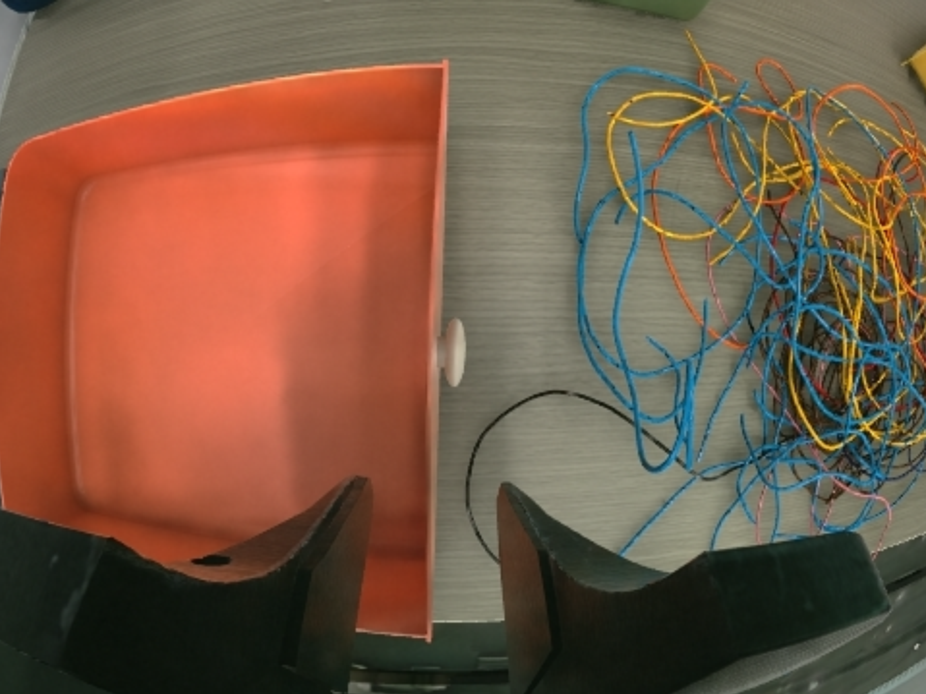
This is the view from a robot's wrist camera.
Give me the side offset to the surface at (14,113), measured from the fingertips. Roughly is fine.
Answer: left: 0.29m
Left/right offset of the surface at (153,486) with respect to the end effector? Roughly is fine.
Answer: left: 0.14m
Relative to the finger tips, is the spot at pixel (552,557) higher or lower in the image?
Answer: lower
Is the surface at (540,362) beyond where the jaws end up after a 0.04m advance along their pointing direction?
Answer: yes
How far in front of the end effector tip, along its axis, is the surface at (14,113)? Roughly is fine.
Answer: 0.17m
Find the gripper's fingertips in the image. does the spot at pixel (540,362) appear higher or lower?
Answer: higher
